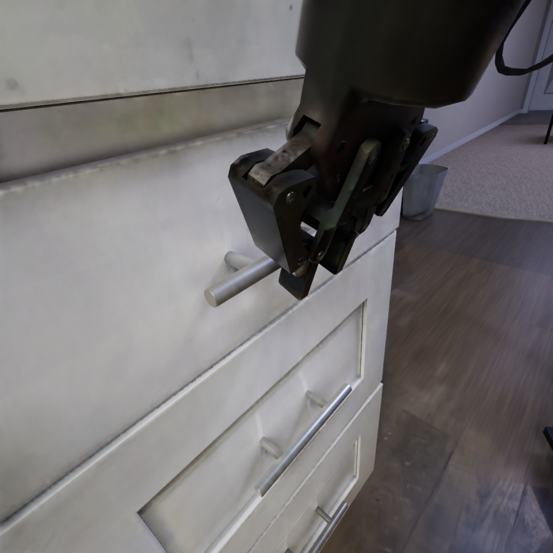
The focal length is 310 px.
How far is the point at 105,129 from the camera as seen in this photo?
0.161m

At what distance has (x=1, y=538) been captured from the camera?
0.521 feet

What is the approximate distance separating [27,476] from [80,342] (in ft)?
0.248

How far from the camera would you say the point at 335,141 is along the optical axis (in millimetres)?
120

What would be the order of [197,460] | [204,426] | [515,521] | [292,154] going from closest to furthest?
[292,154]
[204,426]
[197,460]
[515,521]

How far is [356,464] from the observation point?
2.007 ft

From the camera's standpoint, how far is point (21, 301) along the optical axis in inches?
5.45

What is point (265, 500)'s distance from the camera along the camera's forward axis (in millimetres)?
362

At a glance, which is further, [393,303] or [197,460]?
[393,303]

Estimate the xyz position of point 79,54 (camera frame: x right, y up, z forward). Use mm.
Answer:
(-73, 82, 115)

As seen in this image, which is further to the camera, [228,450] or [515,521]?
[515,521]

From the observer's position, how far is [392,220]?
38.4cm

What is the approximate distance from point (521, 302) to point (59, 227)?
1.614 metres

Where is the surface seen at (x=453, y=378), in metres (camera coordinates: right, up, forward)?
(0.576, -0.333, 1.022)

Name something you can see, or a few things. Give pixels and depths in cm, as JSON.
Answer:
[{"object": "small grey bin", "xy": [426, 177], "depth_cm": 190.9}]

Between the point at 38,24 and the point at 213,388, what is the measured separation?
220mm

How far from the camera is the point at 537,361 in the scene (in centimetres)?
104.7

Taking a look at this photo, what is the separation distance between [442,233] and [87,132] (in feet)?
6.842
